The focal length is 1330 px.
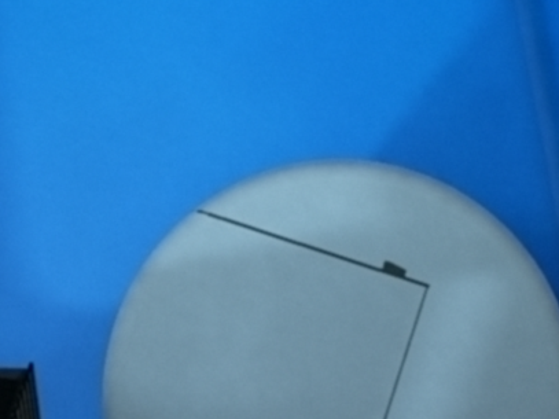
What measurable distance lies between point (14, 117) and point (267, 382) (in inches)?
4.12

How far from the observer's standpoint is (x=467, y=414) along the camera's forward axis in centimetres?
13.5

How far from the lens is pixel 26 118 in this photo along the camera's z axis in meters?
0.225

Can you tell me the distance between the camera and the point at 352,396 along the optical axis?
135 millimetres

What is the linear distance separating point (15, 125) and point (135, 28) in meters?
0.026

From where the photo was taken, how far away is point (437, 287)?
0.137 metres

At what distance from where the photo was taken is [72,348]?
0.219 m

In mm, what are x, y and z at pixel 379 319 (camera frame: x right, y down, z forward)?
(10, 11, 136)

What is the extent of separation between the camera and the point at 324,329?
13.7 centimetres

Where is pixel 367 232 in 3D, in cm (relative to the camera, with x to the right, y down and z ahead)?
(0.9, 0.2, 13.8)

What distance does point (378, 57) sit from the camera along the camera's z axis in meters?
0.224

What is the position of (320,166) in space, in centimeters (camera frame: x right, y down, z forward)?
(0.4, -0.4, 14.0)

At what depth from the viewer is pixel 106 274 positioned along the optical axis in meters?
0.220

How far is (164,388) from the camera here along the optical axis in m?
0.137
